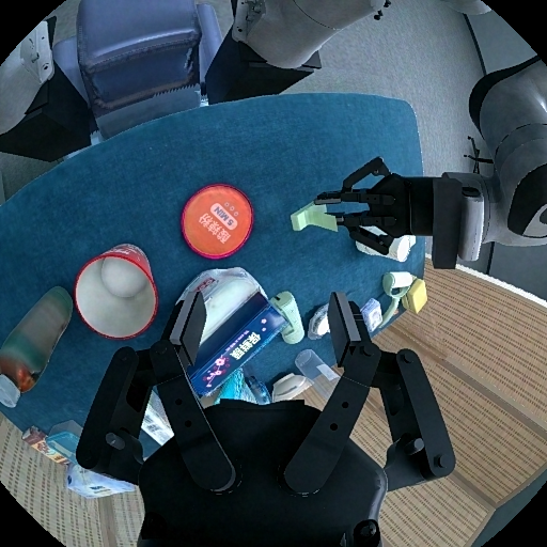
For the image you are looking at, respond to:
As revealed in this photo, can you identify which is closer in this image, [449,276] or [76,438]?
[76,438]

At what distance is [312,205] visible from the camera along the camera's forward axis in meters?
0.300

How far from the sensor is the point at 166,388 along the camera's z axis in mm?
72

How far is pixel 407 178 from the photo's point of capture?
0.232 meters

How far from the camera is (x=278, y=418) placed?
7.0cm

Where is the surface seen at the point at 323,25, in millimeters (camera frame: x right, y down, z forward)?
(70, -348, 194)

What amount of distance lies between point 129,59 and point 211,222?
0.319 metres

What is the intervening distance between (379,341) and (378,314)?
670 mm

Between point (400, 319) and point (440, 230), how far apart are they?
1096mm

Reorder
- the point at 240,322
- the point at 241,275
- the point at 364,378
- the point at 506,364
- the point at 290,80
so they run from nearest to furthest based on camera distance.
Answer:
the point at 364,378 → the point at 240,322 → the point at 241,275 → the point at 290,80 → the point at 506,364

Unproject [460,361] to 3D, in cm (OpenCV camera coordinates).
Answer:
(83.6, 39.3, 77.0)

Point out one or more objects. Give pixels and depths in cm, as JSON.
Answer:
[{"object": "dark blue box", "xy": [221, 348], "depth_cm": 27.5}, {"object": "clear bottle", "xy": [328, 380], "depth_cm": 46.8}, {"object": "red instant noodle bucket", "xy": [127, 306], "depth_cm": 31.5}, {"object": "tea bottle", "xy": [36, 335], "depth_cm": 16.9}, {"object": "yellow sponge", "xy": [415, 293], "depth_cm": 63.8}]

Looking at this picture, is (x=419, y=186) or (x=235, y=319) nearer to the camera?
(x=419, y=186)

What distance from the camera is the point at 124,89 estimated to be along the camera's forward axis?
0.294 m

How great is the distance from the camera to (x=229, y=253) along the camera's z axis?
39.0 cm

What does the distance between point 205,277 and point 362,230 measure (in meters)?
0.244

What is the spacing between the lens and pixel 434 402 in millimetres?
68

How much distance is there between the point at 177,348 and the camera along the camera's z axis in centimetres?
9.8
